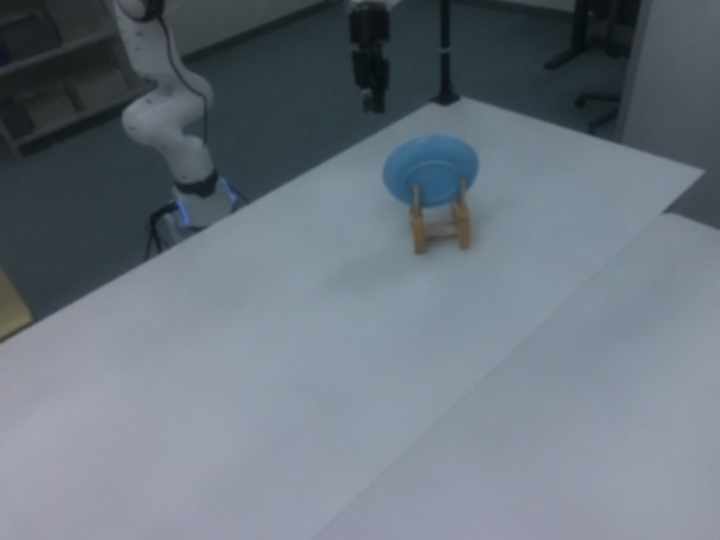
- Depth of the wooden plate rack @ (463, 218) from the viewer, in centimetres? No need to be exact. Just the number.
= 118
- Depth of the blue plate @ (435, 180) from the viewer, in centimetres? No need to be exact. Just the number.
= 114
- Depth of the spot at (659, 161) from the viewer, in centimetres? No need to be exact. Just the number.
= 139
- Depth of the spot at (179, 357) from the viewer, in centimetres? No need to be exact. Just the number.
= 111
- Depth of the spot at (136, 476) from the viewer, in centimetres? No need to be exact. Just the number.
= 92
- Depth of the spot at (659, 190) from the viewer, in centimetres? No need to be exact. Just the number.
= 130
